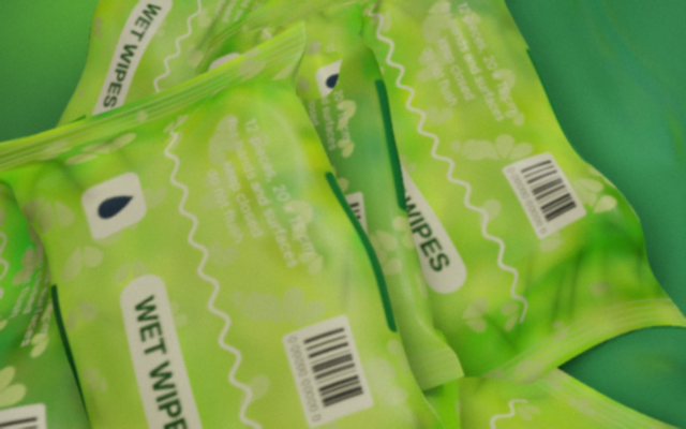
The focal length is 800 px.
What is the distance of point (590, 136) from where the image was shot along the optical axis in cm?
26.0

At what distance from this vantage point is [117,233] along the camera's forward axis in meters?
0.210

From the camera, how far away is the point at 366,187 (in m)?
0.230

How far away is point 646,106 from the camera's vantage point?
10.14 inches

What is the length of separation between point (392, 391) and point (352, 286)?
0.027 metres

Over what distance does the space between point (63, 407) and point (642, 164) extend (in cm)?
18.3

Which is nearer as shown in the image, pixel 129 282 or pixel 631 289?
pixel 129 282

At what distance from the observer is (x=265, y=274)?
0.659 ft

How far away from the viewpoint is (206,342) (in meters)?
0.199

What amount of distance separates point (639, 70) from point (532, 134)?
5.6 centimetres

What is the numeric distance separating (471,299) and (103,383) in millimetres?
99

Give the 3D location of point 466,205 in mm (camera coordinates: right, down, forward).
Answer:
(35, -3, 225)

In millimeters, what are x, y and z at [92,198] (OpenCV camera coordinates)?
(-67, -4, 212)

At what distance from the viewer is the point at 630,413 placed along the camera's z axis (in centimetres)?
21.9

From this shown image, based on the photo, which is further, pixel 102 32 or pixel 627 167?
pixel 102 32

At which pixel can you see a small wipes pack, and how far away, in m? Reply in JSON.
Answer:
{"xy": [542, 271], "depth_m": 0.224}

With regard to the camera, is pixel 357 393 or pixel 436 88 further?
pixel 436 88

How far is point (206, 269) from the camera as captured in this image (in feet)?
0.669
